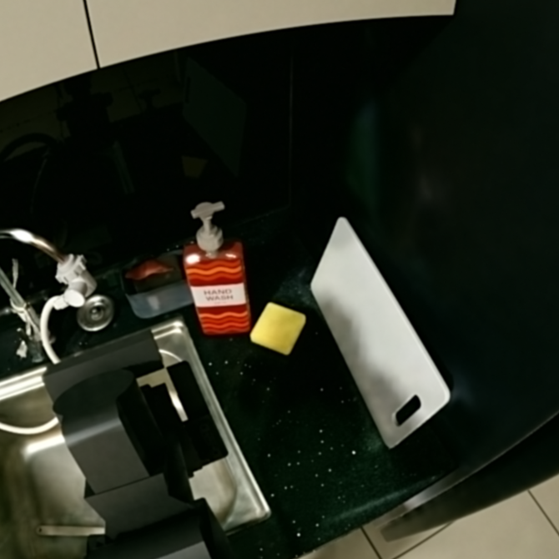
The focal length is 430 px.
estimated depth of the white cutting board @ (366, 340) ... 67 cm.
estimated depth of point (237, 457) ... 66 cm.
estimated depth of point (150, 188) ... 73 cm.
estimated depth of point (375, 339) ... 64 cm.
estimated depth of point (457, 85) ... 36 cm.
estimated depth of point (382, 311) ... 62 cm.
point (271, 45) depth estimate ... 62 cm.
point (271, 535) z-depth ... 56 cm.
